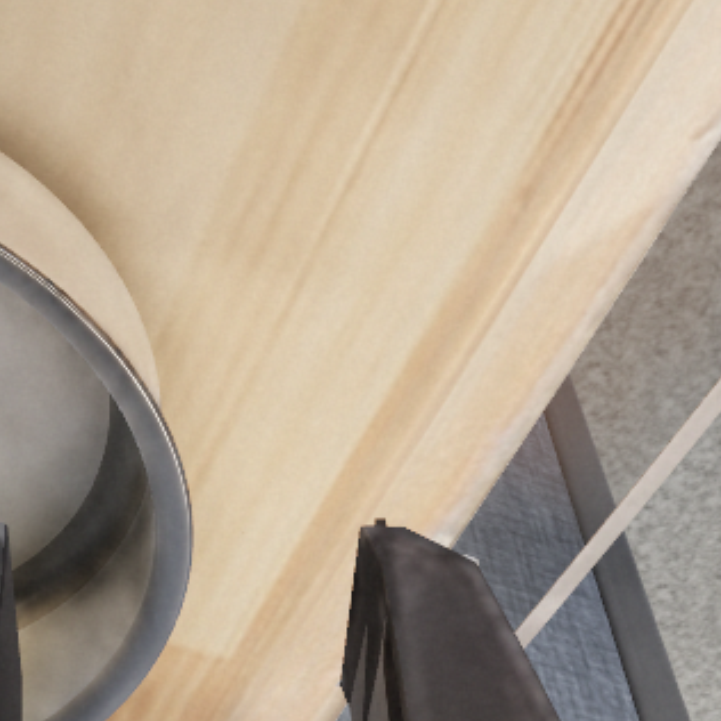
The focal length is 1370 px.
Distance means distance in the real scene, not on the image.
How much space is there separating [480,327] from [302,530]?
1.55 inches

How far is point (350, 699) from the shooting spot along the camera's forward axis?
136 mm

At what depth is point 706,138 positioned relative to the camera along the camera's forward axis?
160mm

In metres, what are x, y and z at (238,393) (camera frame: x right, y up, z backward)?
(-0.016, -0.004, -0.174)

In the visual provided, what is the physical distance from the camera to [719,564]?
1.054m

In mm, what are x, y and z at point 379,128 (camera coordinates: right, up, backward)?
(2, 25, -155)

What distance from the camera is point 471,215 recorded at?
0.532ft

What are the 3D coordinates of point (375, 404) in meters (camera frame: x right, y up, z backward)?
(0.002, -0.006, -0.177)

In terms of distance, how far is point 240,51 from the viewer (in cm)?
14.8

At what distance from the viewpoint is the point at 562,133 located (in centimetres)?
15.7

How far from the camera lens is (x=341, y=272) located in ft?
0.541

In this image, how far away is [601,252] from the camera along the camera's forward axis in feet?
0.547

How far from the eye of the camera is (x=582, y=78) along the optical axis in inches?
6.06
